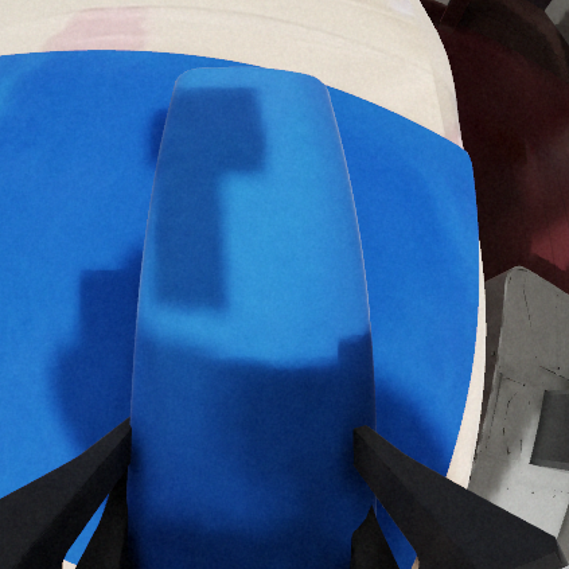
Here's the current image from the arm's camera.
From the camera's point of view, which is nearer: the spot at column 110, row 78 or the spot at column 233, row 431?
Answer:
The spot at column 233, row 431
distance camera the spot at column 3, row 306
Answer:
About 14.1cm
checking depth order, the spot at column 507, row 197 or the spot at column 144, row 113 nearer the camera?
Answer:
The spot at column 144, row 113
Which is closer: the spot at column 230, row 82, the spot at column 517, row 396?
Answer:
The spot at column 230, row 82
What is the distance between the spot at column 507, row 197 and the spot at column 517, row 396, measured point to point?
Answer:
About 66.3cm
